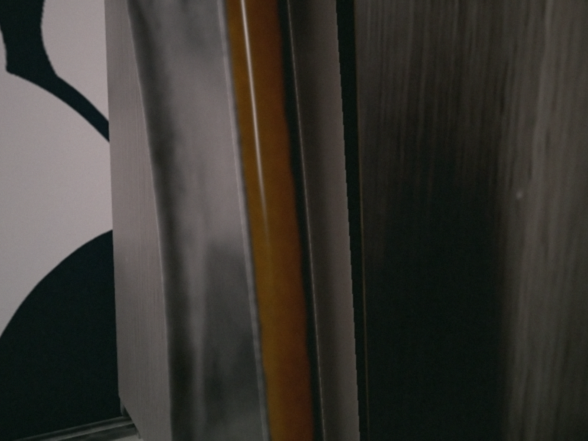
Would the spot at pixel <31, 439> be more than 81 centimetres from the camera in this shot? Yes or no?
No
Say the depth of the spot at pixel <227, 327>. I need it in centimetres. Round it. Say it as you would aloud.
Eighteen centimetres
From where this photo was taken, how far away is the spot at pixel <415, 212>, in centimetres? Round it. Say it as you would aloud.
Seventeen centimetres
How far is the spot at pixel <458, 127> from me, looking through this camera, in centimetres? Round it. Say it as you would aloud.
Fifteen centimetres
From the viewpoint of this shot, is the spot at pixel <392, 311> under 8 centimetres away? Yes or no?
No
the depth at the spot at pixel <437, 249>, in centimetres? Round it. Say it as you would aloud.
Sixteen centimetres
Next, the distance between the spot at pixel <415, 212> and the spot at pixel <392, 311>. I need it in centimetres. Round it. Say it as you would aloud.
Three centimetres
